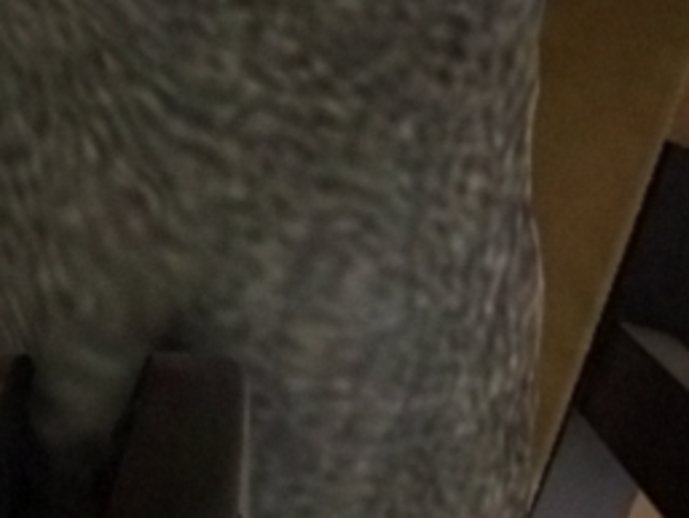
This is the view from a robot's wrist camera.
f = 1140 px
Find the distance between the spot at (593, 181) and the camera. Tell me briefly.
I'd say 18 in.

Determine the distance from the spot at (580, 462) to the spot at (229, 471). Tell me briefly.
Around 35 in.

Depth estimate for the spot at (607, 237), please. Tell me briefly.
Maybe 18 in.

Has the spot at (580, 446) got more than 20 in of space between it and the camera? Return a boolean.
True

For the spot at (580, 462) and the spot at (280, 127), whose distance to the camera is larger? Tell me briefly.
The spot at (580, 462) sits farther back.

